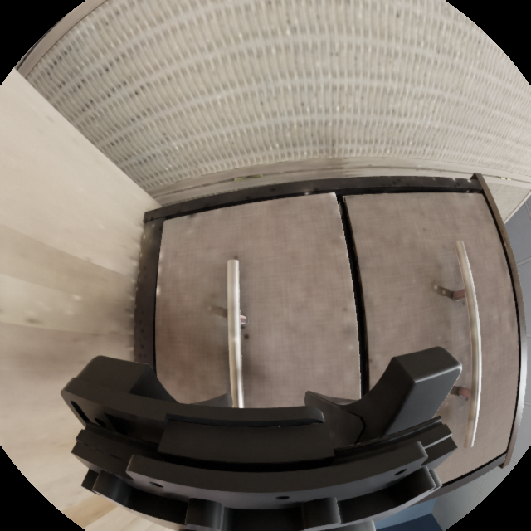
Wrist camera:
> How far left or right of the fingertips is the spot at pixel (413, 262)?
right by 140mm
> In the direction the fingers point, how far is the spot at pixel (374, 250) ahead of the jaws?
80mm
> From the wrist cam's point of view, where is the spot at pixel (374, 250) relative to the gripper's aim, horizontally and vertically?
right by 102mm, up by 89mm
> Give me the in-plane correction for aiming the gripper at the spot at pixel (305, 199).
right by 40mm, up by 132mm
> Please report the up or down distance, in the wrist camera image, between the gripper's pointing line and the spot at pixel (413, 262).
up by 81mm
